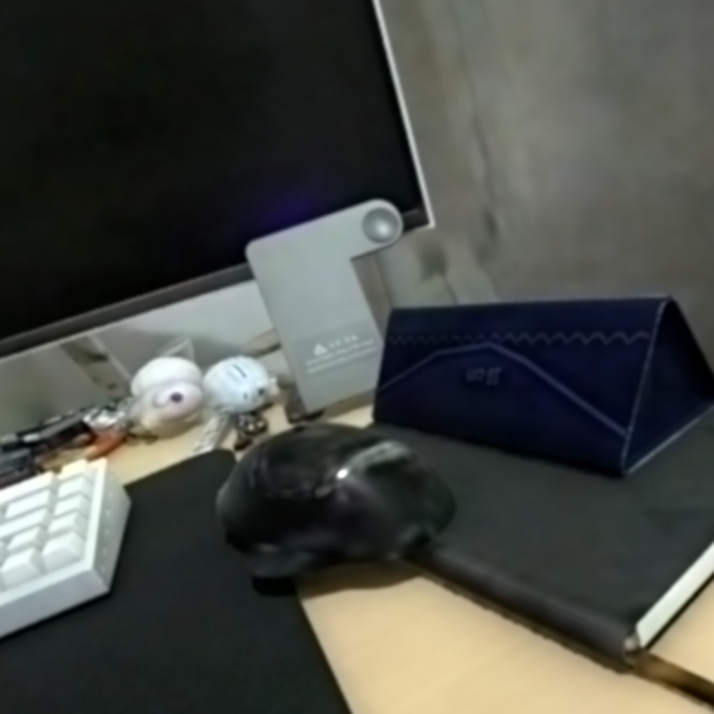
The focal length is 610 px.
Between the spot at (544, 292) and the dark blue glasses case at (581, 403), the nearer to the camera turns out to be the dark blue glasses case at (581, 403).
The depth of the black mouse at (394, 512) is 0.21 m.
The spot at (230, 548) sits 0.29 m from the camera.
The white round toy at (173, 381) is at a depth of 0.54 m.
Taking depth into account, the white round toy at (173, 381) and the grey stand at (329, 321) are 0.17 m apart.
